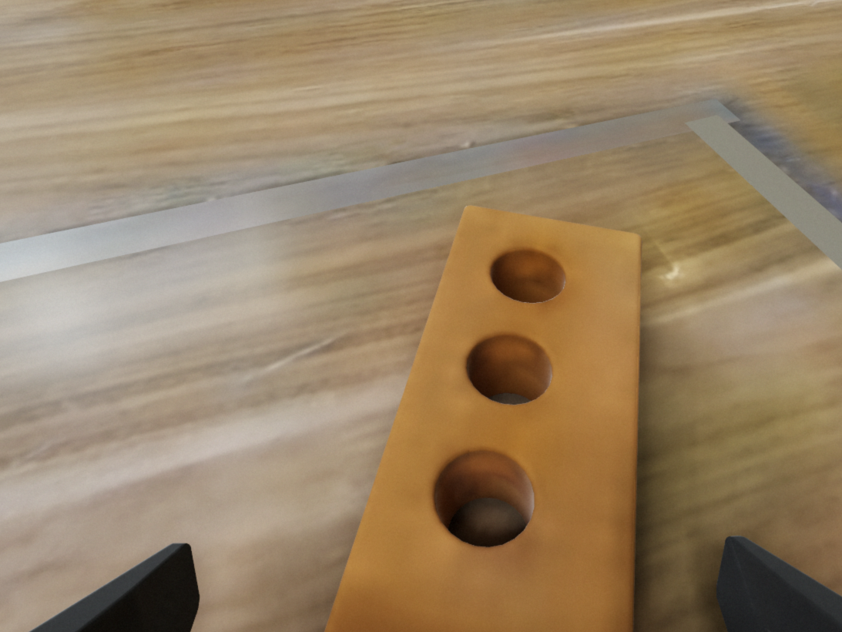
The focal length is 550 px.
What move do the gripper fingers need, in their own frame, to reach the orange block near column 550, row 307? Move 0.8 in to the right, 1.3 in up and 1.8 in forward.
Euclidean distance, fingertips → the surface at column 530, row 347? Estimated at 1.9 in.
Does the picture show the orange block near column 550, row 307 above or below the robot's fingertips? In the picture, the orange block near column 550, row 307 is above the robot's fingertips.
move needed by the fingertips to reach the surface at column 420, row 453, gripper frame Go 0.3 in to the left, 0.6 in up and 0.6 in forward.
